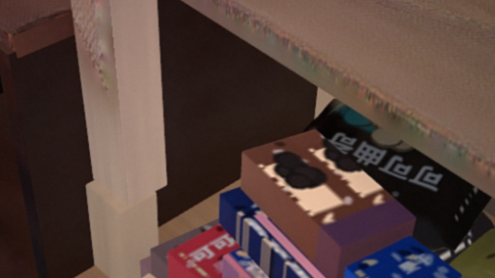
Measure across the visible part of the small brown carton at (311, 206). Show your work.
True span ≈ 5.9 cm
Opposite edges: (285, 233), (355, 165)
Span in the image = sqrt((355 - 285)^2 + (233 - 165)^2) = 98 px
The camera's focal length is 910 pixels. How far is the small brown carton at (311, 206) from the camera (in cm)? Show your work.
Distance = focal length * true span / span in the image = 910 * 5.9 / 98 = 54.8 cm
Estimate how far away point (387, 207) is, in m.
0.515
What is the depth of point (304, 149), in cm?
56.1
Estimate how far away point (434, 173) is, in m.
0.721
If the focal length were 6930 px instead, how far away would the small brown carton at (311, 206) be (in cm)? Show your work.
Distance = focal length * true span / span in the image = 6930 * 5.9 / 98 = 417.2 cm
